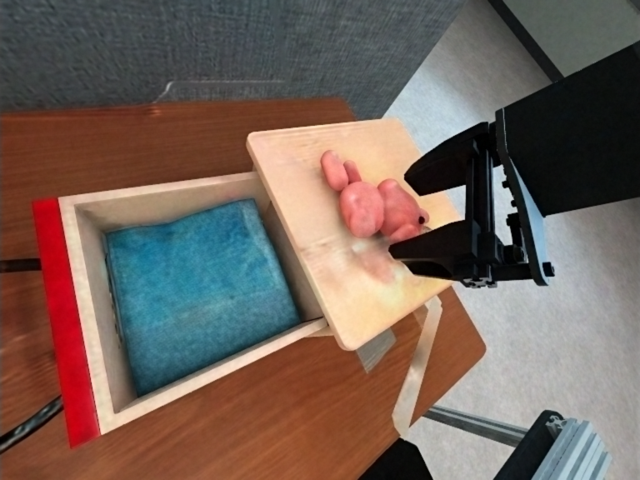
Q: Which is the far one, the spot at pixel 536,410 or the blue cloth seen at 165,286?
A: The spot at pixel 536,410
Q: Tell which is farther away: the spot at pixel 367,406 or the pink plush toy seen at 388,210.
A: The spot at pixel 367,406
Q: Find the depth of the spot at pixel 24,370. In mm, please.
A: 166 mm
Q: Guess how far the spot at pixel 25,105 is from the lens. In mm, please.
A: 223 mm
